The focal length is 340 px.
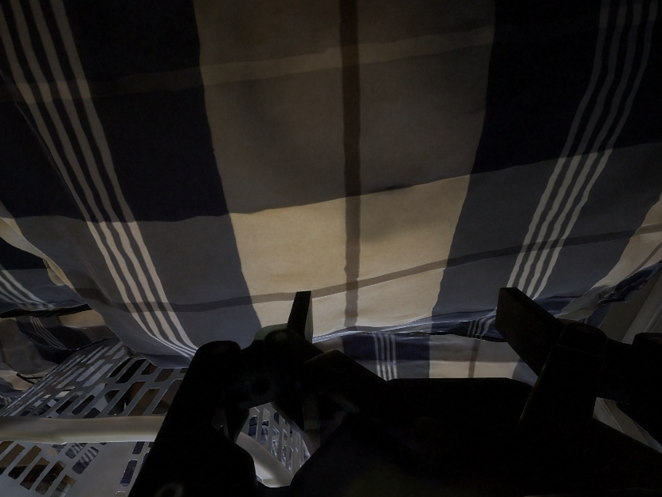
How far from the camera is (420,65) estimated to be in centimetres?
18.8

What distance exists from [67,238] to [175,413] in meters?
0.23

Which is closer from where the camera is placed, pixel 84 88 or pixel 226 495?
pixel 226 495

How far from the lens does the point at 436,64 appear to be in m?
0.19

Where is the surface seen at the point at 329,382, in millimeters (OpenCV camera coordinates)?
(0, 34, 82)

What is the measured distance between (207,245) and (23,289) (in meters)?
0.34

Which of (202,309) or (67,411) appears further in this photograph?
(67,411)

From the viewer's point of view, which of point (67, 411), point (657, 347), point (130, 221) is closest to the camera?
point (657, 347)

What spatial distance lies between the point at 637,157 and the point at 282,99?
24.5 centimetres

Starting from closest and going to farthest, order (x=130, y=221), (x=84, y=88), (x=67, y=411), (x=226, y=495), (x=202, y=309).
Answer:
(x=226, y=495) < (x=84, y=88) < (x=130, y=221) < (x=202, y=309) < (x=67, y=411)

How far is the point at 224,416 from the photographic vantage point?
0.288 feet

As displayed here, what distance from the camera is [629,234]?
0.908 feet

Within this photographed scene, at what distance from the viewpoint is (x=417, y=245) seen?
0.810ft

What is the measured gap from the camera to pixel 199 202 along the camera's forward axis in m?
0.21

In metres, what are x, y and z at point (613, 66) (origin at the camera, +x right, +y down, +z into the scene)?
(0.161, -0.104, 0.200)

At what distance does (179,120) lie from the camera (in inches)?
7.46

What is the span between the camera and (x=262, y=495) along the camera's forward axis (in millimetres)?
67

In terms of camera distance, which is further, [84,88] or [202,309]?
[202,309]

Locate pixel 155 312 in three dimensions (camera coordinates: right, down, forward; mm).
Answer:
(-137, 50, 260)

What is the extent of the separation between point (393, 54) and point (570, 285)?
0.26 meters

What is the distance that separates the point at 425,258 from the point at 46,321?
695 millimetres

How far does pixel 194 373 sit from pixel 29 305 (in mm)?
506

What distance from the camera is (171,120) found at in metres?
0.19
